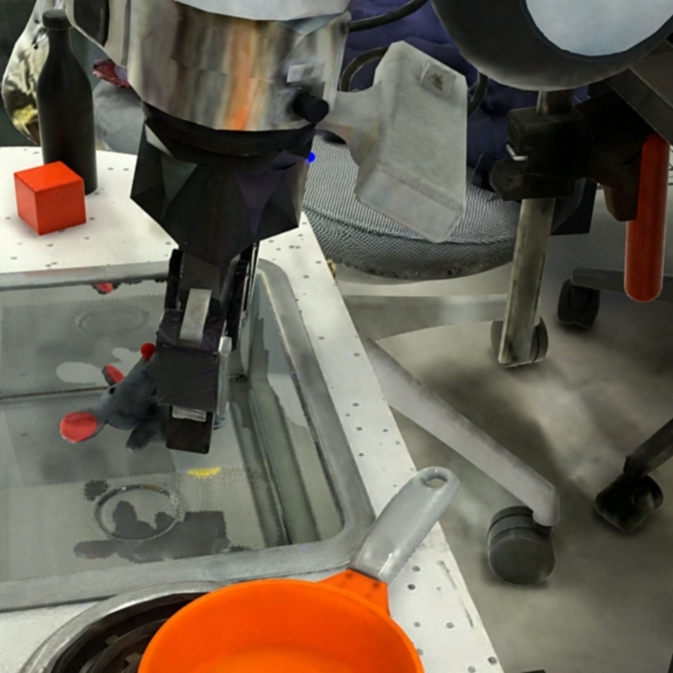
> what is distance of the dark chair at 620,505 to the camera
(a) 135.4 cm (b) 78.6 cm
(a) 135.4 cm
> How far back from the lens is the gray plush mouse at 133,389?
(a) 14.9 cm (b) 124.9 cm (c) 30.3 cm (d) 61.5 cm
(d) 61.5 cm
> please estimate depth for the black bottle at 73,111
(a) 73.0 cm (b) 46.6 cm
(a) 73.0 cm
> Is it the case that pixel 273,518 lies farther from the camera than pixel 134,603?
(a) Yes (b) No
(a) Yes
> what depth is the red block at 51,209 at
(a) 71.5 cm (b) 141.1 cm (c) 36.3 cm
(a) 71.5 cm
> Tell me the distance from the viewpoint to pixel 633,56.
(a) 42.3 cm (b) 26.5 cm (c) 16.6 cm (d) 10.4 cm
(a) 42.3 cm
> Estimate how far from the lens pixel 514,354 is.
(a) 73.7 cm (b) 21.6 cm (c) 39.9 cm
(a) 73.7 cm
